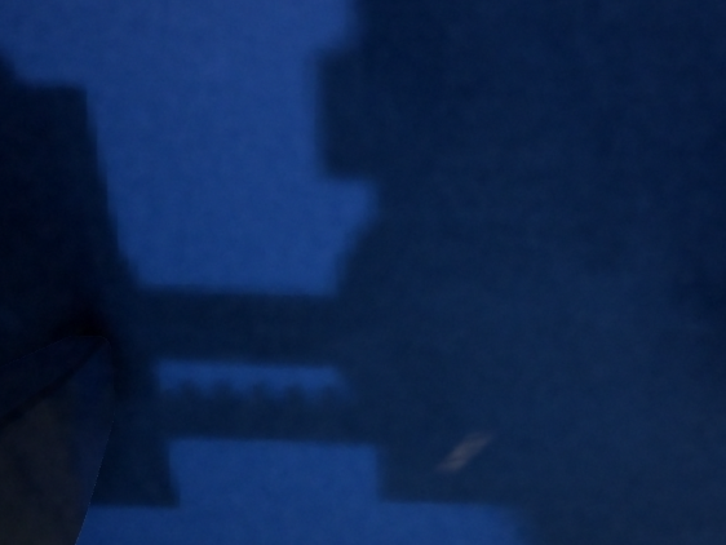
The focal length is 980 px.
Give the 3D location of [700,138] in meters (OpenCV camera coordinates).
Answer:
(0.031, -0.012, 0.091)

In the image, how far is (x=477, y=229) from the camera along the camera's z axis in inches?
3.89

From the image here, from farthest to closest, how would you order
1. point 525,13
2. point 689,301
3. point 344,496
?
point 344,496, point 689,301, point 525,13

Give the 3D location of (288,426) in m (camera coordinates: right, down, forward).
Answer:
(-0.009, 0.019, 0.119)

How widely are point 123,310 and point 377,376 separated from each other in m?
0.03

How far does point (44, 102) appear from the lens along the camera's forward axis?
0.09 metres

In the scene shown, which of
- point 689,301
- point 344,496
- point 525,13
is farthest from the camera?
point 344,496

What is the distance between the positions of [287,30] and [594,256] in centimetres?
3.9

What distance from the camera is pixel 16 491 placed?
0.287ft

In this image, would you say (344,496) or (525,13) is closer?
(525,13)

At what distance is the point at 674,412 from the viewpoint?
0.378 feet

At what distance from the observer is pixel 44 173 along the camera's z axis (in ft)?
0.32

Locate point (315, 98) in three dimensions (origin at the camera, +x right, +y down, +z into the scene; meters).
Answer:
(-0.004, -0.016, 0.090)

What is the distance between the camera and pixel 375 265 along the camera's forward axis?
0.10 metres

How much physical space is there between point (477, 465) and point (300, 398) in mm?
25

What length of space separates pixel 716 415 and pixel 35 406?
0.08 m

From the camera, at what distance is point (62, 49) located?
0.09 meters

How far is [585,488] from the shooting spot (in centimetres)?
12.5

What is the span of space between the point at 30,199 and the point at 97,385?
2.1cm

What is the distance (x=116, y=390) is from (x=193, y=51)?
46 mm

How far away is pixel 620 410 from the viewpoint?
11.5 centimetres

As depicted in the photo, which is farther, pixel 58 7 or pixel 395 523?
pixel 395 523

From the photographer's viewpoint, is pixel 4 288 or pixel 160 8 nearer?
pixel 160 8
